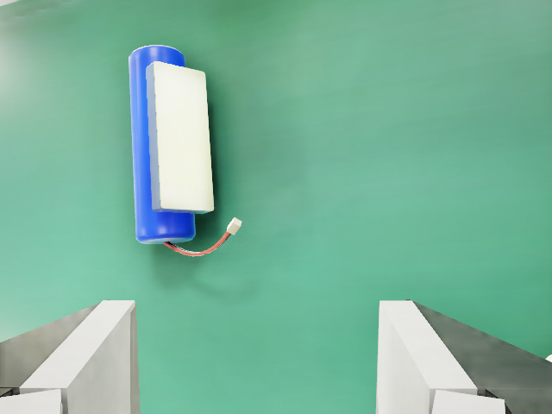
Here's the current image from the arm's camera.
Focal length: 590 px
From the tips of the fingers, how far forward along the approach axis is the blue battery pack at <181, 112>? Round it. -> ~0.09 m
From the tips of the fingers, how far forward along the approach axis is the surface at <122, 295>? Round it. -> ~0.10 m
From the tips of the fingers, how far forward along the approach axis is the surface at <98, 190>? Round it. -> ~0.11 m
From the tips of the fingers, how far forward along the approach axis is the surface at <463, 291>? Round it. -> ~0.05 m
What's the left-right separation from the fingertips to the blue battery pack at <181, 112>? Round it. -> 0.03 m to the left
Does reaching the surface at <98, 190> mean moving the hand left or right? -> left
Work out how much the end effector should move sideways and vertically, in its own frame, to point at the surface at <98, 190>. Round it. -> 0.06 m to the left, 0.02 m up
